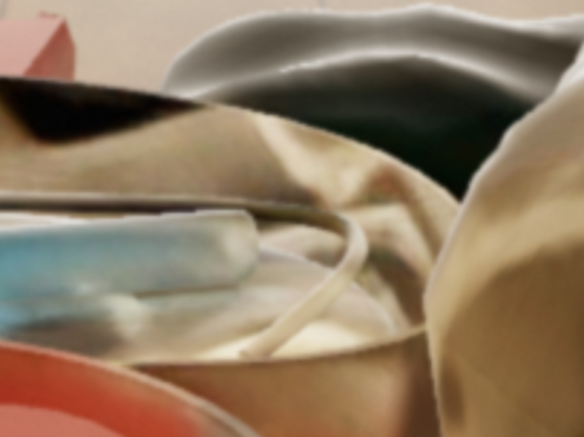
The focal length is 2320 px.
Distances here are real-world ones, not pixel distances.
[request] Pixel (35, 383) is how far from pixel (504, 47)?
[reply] 0.467 meters.
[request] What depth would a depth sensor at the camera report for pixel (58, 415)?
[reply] 0.381 meters.
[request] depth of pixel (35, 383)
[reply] 0.391 meters.
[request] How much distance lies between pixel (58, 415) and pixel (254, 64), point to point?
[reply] 0.453 meters.
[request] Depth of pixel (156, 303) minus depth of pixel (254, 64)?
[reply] -0.260 meters.
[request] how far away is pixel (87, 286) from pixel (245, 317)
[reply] 0.042 meters.
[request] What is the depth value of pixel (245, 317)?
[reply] 0.562 meters.
